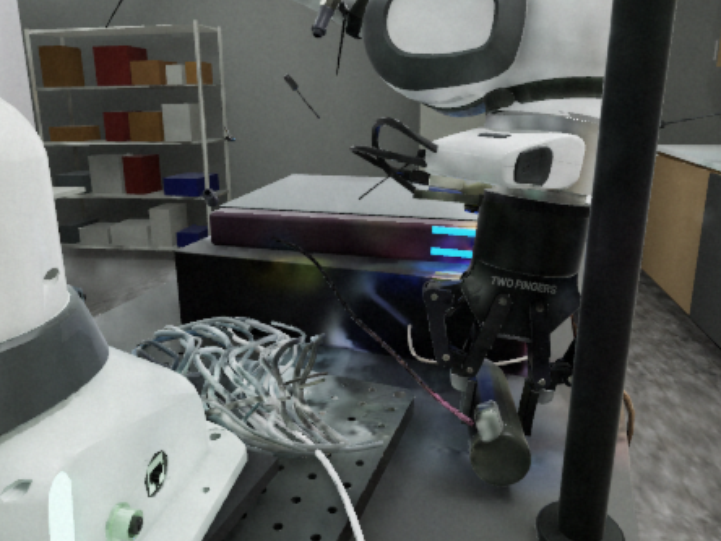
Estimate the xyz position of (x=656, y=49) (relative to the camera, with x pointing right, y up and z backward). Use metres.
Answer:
(0.134, 0.100, -0.263)

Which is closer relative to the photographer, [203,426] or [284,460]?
[203,426]

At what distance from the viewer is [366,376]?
0.57 meters

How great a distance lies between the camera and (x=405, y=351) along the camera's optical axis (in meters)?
0.60

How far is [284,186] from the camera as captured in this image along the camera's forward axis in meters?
0.81

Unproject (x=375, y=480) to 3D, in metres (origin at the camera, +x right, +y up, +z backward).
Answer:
(0.011, -0.147, -0.414)

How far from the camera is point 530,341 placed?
1.379 feet

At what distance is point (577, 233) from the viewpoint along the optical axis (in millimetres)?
383

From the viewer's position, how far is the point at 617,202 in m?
0.29

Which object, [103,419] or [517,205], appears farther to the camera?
[517,205]

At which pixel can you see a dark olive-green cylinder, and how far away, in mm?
(504, 428), 399 mm

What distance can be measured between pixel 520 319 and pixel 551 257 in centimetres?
5.7

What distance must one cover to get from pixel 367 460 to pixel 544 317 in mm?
161

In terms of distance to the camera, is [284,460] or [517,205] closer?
[517,205]

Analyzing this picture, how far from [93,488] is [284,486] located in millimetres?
162

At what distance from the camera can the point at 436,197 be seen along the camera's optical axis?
1.352 feet

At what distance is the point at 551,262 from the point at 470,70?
0.440ft

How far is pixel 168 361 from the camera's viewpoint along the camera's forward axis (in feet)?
1.85
